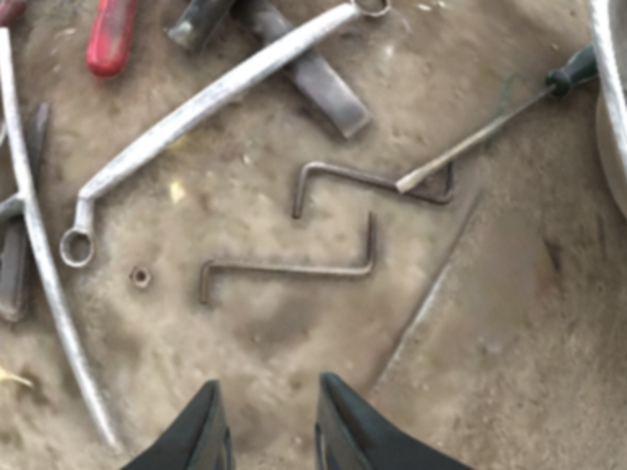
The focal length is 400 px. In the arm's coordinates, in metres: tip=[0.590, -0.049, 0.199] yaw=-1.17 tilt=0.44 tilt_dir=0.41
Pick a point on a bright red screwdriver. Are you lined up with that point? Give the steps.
Bright red screwdriver: at (115, 52)
Where the gripper would land: (261, 319)
Gap right in the picture ~ -0.086 m
Gap up in the picture ~ 0.177 m
Picture right, in the arm's axes = (cos(yaw), sin(yaw)) = (cos(-1.17), sin(-1.17)) = (0.390, -0.921)
Picture up, in the arm's axes = (-sin(yaw), cos(yaw)) = (0.921, 0.390)
Move = gap right * picture right + gap up * picture up = -0.086 * (0.390, -0.921) + 0.177 * (0.921, 0.390) = (0.129, 0.148) m
Goal = tip + move = (0.590, -0.049) + (0.129, 0.148) = (0.719, 0.099) m
Length of the move = sqrt(0.129**2 + 0.148**2) = 0.196 m
Lined up (within 0.02 m)? 0.196 >= 0.02, so no
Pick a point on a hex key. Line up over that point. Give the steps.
Hex key: at (233, 265)
Where the gripper would land: (261, 319)
Gap right in the picture ~ -0.015 m
Gap up in the picture ~ 0.034 m
Picture right, in the arm's axes = (cos(yaw), sin(yaw)) = (cos(-1.17), sin(-1.17)) = (0.390, -0.921)
Picture up, in the arm's axes = (-sin(yaw), cos(yaw)) = (0.921, 0.390)
Move = gap right * picture right + gap up * picture up = -0.015 * (0.390, -0.921) + 0.034 * (0.921, 0.390) = (0.025, 0.027) m
Goal = tip + move = (0.590, -0.049) + (0.025, 0.027) = (0.615, -0.022) m
Length of the move = sqrt(0.025**2 + 0.027**2) = 0.037 m
Lined up before moving (within 0.02 m)? 0.037 >= 0.02, so no
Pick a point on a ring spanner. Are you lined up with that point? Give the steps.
Ring spanner: at (204, 107)
Where the gripper would land: (261, 319)
Gap right in the picture ~ -0.026 m
Gap up in the picture ~ 0.131 m
Picture right, in the arm's axes = (cos(yaw), sin(yaw)) = (cos(-1.17), sin(-1.17)) = (0.390, -0.921)
Picture up, in the arm's axes = (-sin(yaw), cos(yaw)) = (0.921, 0.390)
Move = gap right * picture right + gap up * picture up = -0.026 * (0.390, -0.921) + 0.131 * (0.921, 0.390) = (0.111, 0.075) m
Goal = tip + move = (0.590, -0.049) + (0.111, 0.075) = (0.701, 0.026) m
Length of the move = sqrt(0.111**2 + 0.075**2) = 0.134 m
Lined up (within 0.02 m)? 0.134 >= 0.02, so no
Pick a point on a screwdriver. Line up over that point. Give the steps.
Screwdriver: at (559, 88)
Where the gripper would land: (261, 319)
Gap right in the picture ~ 0.244 m
Gap up in the picture ~ 0.148 m
Picture right, in the arm's axes = (cos(yaw), sin(yaw)) = (cos(-1.17), sin(-1.17)) = (0.390, -0.921)
Picture up, in the arm's axes = (-sin(yaw), cos(yaw)) = (0.921, 0.390)
Move = gap right * picture right + gap up * picture up = 0.244 * (0.390, -0.921) + 0.148 * (0.921, 0.390) = (0.231, -0.167) m
Goal = tip + move = (0.590, -0.049) + (0.231, -0.167) = (0.821, -0.216) m
Length of the move = sqrt(0.231**2 + (-0.167)**2) = 0.285 m
Lined up before moving (within 0.02 m)? 0.285 >= 0.02, so no
